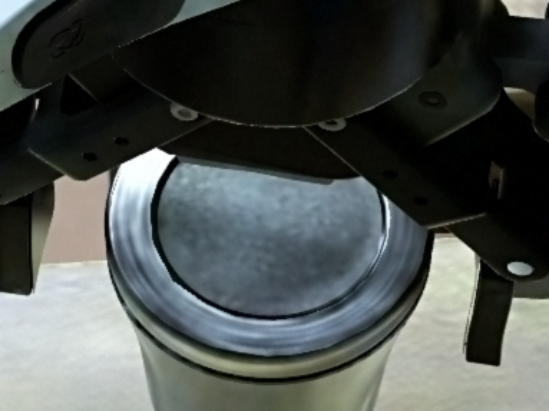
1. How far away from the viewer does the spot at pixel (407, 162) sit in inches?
about 27.5 inches
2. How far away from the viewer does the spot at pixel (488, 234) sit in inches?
about 28.4 inches
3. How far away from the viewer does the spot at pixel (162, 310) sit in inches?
about 29.2 inches
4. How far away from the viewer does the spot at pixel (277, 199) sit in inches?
about 29.8 inches
